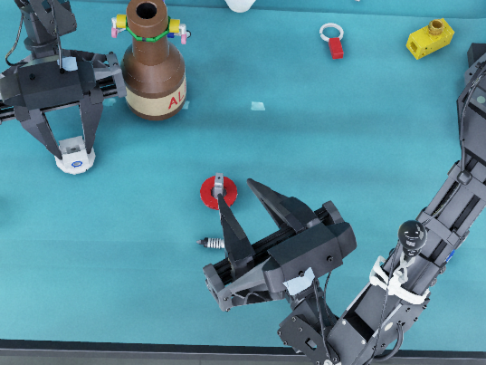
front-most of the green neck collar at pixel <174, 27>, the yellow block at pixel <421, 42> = green neck collar
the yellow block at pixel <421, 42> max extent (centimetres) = 6.1
